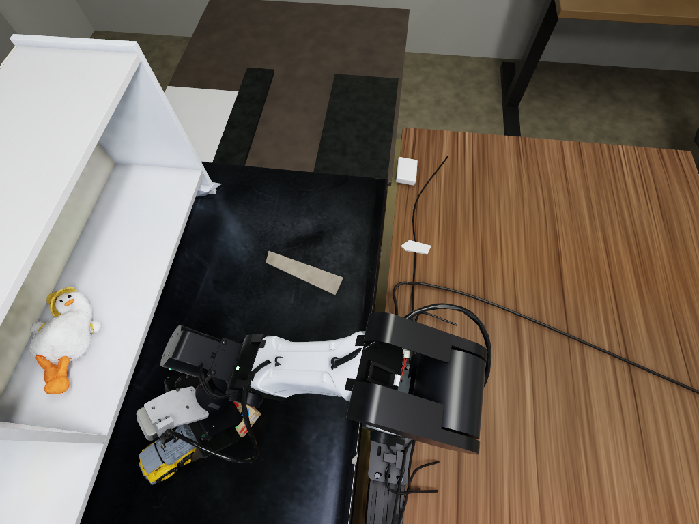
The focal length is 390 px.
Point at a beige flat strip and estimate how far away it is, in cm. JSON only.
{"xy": [308, 271], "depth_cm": 83.4}
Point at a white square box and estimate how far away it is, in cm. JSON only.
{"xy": [408, 172], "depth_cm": 96.7}
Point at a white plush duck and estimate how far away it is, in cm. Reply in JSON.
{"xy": [62, 336], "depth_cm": 62.4}
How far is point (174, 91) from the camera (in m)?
1.099
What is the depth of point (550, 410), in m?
0.738
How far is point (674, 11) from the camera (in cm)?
126.1
